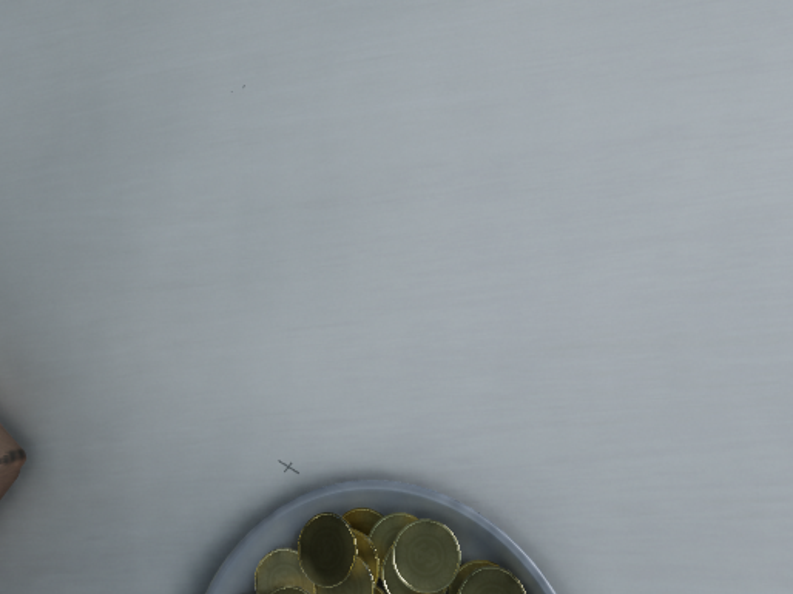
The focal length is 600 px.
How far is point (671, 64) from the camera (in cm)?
31.8
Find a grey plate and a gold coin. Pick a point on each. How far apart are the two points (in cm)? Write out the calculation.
Grey plate: pixel (475, 526), depth: about 28.5 cm
Gold coin: pixel (290, 570), depth: about 30.6 cm
Difference in the image plane: about 9.9 cm
Depth difference = 30.6 - 28.5 = 2.1 cm
Distance = sqrt(difference in the image plane^2 + depth difference^2) = sqrt(9.9^2 + 2.1^2) = 10.1 cm
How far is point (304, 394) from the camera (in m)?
0.327
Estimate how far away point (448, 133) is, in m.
0.337
